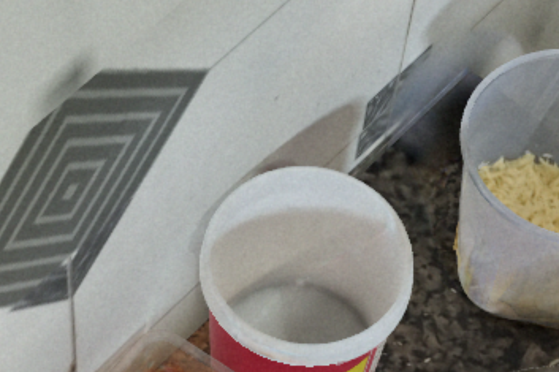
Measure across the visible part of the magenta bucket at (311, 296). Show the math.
Actual span ≈ 17.3 cm
Edge pixels: (204, 298), (410, 298)
Apparent span = 410 - 204 = 206 px
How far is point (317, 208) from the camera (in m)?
1.78
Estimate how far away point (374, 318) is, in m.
1.84
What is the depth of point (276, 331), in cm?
186.1
